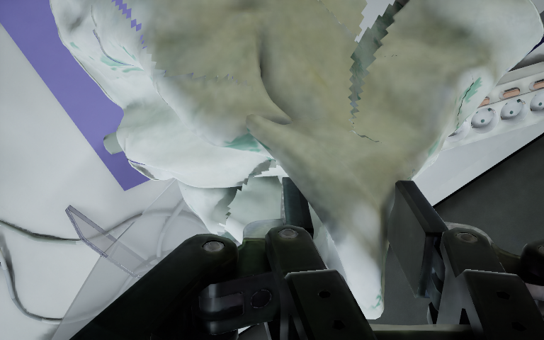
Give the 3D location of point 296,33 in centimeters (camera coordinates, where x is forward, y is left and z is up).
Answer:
(17.5, -0.9, 4.9)

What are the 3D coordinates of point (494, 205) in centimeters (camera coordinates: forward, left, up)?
(75.1, -33.8, -5.4)

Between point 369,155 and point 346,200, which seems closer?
point 346,200

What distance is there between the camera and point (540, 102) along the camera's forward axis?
2.322 feet

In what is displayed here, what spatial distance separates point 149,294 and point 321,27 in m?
0.12

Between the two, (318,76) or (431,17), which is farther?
(431,17)

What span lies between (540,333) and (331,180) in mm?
63

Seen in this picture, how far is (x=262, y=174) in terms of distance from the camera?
0.19 meters

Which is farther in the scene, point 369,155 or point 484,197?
point 484,197

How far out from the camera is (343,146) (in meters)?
0.15

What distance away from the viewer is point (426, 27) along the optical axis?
0.728 feet

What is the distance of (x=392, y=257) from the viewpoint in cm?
82.8

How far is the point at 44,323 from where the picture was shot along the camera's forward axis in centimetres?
92.5

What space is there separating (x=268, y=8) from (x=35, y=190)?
0.72m

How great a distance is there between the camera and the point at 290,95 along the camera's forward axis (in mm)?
161

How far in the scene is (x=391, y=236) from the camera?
16.5 centimetres

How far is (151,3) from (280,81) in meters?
0.05

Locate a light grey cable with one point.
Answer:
(44,240)
